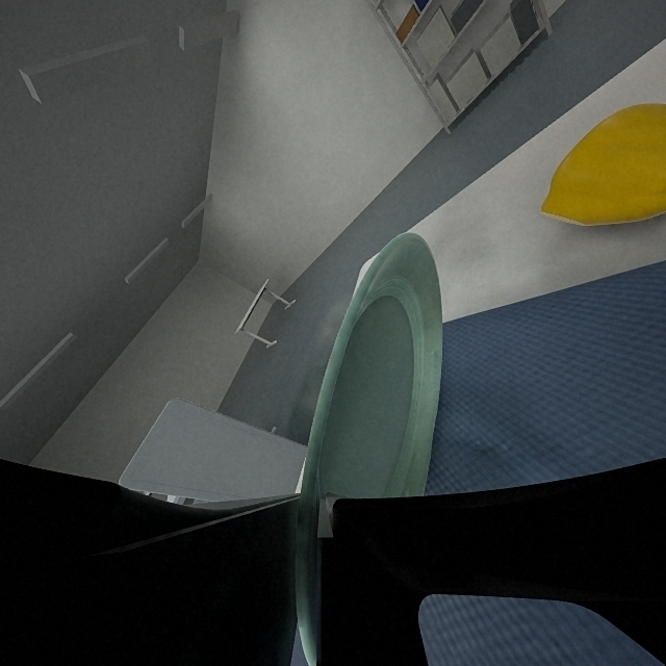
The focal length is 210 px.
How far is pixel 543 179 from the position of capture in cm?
29.6

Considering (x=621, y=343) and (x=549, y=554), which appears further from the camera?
(x=621, y=343)

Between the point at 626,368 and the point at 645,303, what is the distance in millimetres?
47

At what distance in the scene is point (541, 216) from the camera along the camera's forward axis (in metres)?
0.27

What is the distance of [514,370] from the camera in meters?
0.17

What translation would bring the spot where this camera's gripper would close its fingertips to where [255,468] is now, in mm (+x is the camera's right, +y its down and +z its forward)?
(-444, 729, 1130)

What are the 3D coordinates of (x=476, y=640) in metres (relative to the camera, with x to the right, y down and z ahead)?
(0.084, 0.181, 0.122)

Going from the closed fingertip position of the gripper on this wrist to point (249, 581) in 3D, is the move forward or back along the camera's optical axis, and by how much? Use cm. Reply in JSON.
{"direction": "back", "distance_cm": 4.7}

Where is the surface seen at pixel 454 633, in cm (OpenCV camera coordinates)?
(7.6, 18.8, 12.9)

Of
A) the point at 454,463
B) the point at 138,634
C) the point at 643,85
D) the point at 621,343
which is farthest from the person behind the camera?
the point at 643,85

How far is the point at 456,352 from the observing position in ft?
0.72

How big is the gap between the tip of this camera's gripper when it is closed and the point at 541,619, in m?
0.15

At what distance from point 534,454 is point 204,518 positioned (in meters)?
0.20

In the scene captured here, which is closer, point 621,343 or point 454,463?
point 621,343

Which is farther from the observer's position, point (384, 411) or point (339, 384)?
point (384, 411)

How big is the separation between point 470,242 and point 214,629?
44.6cm

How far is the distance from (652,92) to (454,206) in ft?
0.75

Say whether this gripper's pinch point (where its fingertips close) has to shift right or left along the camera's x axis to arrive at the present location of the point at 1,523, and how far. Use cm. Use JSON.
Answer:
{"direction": "left", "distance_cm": 1.9}

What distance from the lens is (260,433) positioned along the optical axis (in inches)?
49.54

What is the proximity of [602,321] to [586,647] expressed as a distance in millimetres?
177

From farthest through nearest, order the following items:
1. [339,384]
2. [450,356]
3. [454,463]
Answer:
[450,356] → [454,463] → [339,384]

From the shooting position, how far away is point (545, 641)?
0.345ft

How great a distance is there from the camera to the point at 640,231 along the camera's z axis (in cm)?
18.9

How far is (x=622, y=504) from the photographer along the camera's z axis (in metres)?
0.01

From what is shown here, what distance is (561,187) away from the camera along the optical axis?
0.20 meters

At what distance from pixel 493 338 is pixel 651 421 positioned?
0.10 meters

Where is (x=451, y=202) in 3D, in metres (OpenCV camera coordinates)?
(0.259, -0.286, 0.453)
